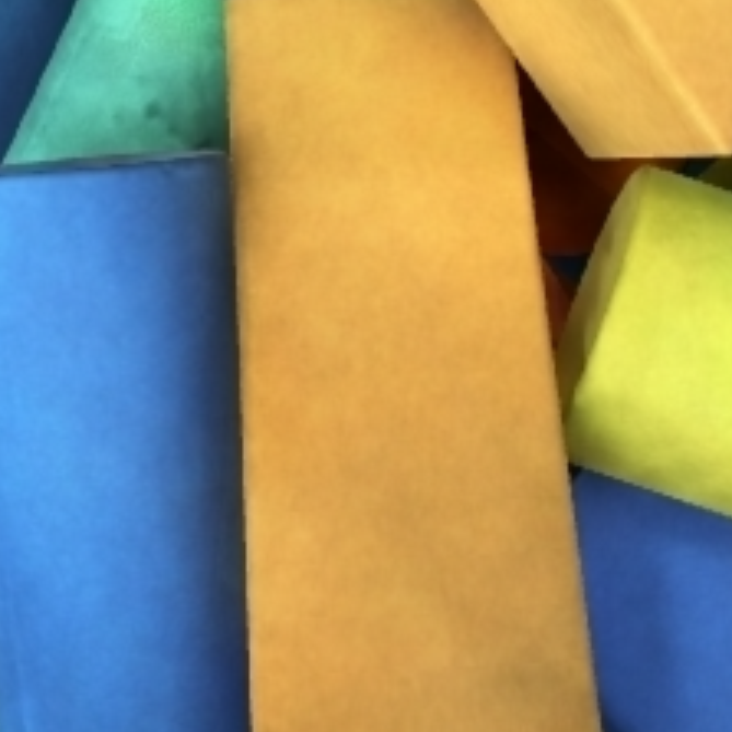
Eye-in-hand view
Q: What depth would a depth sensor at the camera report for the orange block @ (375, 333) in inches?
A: ~7.5in
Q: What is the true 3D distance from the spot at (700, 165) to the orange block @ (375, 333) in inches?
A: ~3.6in
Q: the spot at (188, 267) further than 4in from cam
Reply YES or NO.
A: YES
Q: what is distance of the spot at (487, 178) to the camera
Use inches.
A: ~7.9in
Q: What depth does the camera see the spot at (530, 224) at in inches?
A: ~7.8in
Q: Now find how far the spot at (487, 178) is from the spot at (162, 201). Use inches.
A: ~1.6in
